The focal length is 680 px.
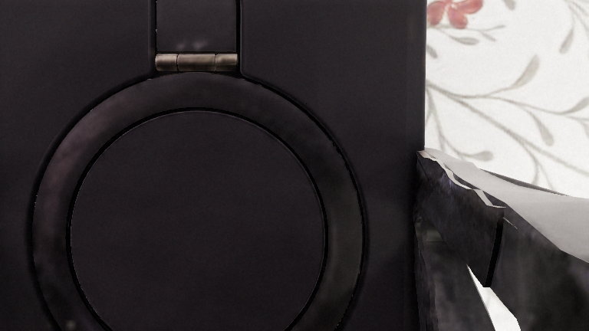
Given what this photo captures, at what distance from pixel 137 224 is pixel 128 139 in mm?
14

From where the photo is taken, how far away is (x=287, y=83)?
11.1 cm

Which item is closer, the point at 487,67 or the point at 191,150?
the point at 191,150

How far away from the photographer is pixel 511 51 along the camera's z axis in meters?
0.184

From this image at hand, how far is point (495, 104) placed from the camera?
0.184 meters

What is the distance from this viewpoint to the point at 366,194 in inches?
4.42

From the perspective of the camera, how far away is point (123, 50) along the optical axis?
0.365 ft

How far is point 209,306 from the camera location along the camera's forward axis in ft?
0.371

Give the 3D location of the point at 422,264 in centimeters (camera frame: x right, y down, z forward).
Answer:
(2.0, 1.6, 10.8)

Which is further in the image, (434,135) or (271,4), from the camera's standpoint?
(434,135)

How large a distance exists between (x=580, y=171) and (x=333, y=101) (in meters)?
0.104

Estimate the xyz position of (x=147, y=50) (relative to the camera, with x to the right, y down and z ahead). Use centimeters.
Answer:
(-2.4, -1.9, 11.1)

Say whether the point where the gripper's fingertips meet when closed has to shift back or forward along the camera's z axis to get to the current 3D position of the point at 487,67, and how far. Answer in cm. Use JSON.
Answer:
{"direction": "forward", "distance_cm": 6.2}

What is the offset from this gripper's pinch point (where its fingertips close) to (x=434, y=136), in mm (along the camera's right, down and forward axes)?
(54, -11, 63)

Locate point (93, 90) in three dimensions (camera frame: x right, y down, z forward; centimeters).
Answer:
(-3.3, -1.2, 11.2)

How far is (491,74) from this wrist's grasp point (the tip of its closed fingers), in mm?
97

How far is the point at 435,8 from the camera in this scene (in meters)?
0.183

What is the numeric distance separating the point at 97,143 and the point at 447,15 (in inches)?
4.26

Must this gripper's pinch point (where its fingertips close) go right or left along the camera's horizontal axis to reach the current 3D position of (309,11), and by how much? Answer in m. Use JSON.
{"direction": "right", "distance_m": 0.019}

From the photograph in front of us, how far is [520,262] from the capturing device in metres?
0.064

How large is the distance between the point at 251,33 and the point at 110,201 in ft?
0.118

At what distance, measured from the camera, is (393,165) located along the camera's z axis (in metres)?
0.112

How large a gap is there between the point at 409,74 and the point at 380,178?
0.058 ft

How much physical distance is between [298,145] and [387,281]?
27mm

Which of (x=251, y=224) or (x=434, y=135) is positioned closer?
(x=251, y=224)
